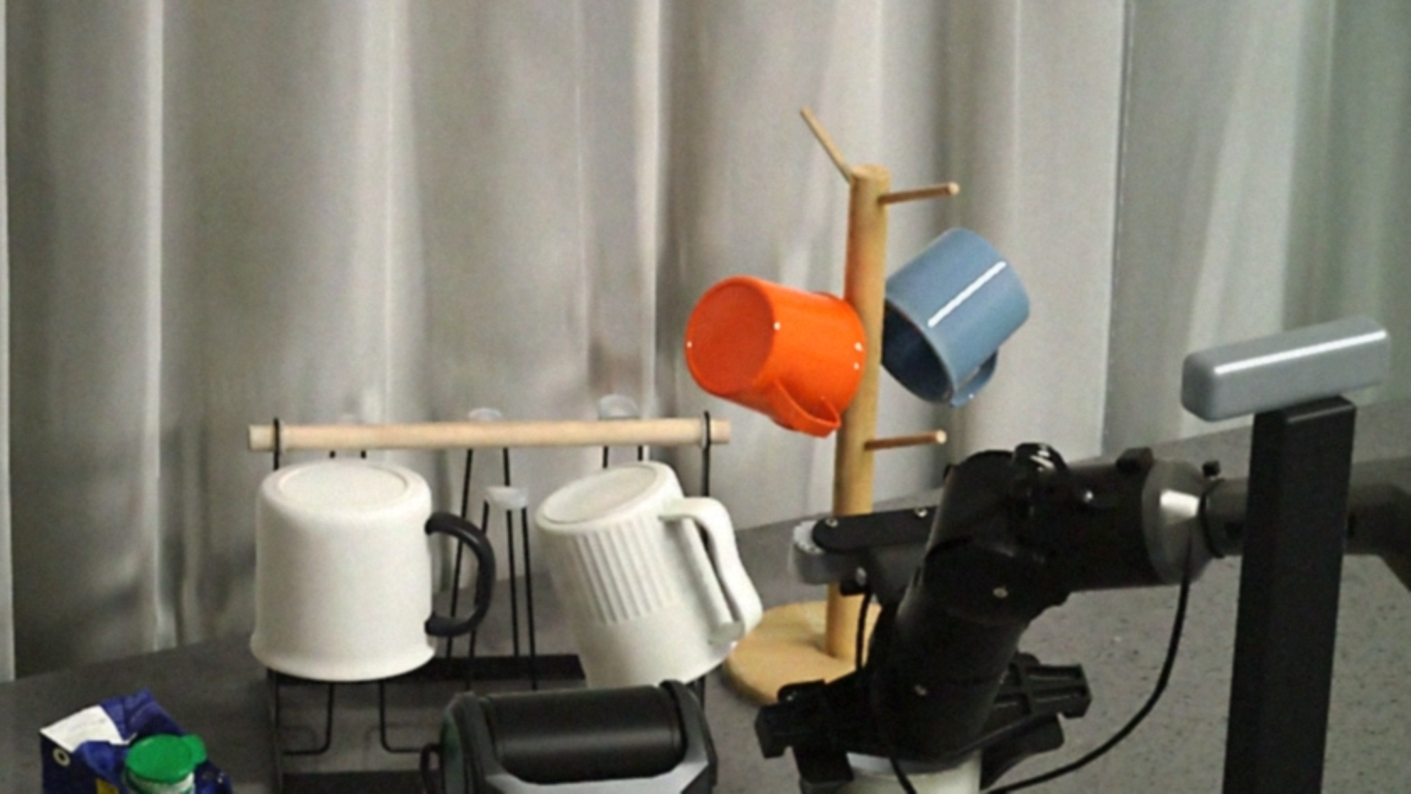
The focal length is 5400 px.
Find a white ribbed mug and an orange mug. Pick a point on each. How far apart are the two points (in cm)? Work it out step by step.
White ribbed mug: pixel (630, 600), depth: about 270.6 cm
Orange mug: pixel (770, 323), depth: about 276.0 cm
Gap across the image: about 15.6 cm
Depth gap = 276.0 - 270.6 = 5.4 cm
Distance = sqrt(gap across the image^2 + depth gap^2) = sqrt(15.6^2 + 5.4^2) = 16.5 cm
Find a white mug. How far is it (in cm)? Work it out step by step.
Location: (335, 544)
Opposite edges: (256, 565), (495, 576)
Span in the image = sqrt((495 - 256)^2 + (576 - 565)^2) = 239 px
Actual span: about 12.0 cm
Depth = focal length * actual span / span in the image = 5400 * 12.0 / 239 = 271.1 cm
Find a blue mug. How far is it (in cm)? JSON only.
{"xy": [942, 291], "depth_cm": 282.6}
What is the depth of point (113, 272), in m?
2.797
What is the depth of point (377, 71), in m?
2.819
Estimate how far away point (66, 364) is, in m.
2.833
